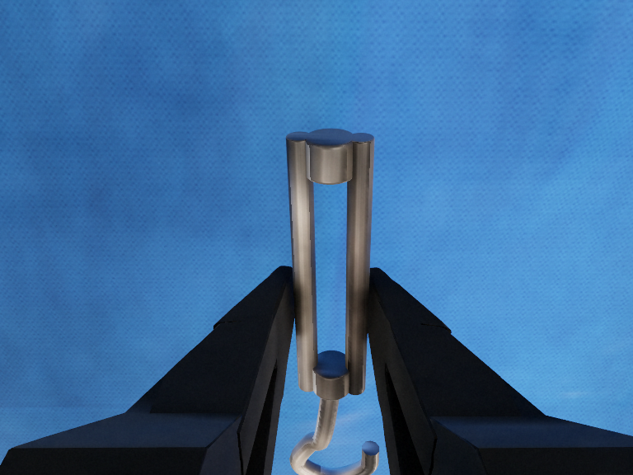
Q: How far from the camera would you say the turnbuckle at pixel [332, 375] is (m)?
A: roughly 0.137m
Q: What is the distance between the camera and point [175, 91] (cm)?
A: roughly 16.5cm
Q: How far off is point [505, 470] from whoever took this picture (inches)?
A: roughly 2.4in
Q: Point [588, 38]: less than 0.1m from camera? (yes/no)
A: no
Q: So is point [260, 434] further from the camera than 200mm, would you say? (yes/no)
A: no
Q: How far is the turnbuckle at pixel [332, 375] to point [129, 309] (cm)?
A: roughly 10.2cm
